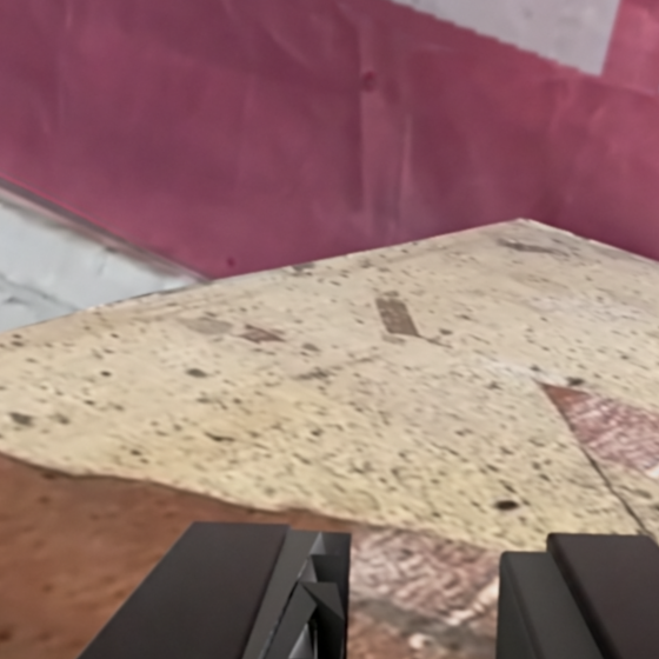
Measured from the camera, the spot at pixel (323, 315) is 40.7 centimeters away.
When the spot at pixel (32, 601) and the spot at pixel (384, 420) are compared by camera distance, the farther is the spot at pixel (384, 420).
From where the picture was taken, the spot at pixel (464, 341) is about 41.0 centimeters away.
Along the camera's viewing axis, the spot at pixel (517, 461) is 32.2 centimeters out.
